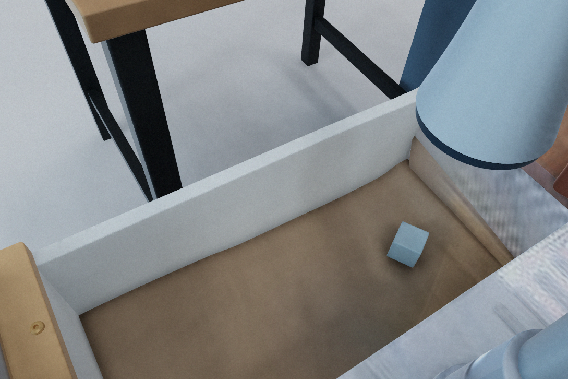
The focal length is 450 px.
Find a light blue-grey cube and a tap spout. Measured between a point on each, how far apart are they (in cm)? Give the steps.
Light blue-grey cube: at (416, 237), depth ≈ 36.7 cm
Tap spout: at (513, 79), depth ≈ 12.5 cm
Gap across the image ≈ 6.9 cm
Depth gap = 36.7 - 12.5 = 24.2 cm
Straight-line distance = √(gap across the image² + depth gap²) = √(6.9² + 24.2²) = 25.2 cm
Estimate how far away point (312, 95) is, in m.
1.14
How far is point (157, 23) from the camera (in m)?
0.38
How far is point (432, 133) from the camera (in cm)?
15.0
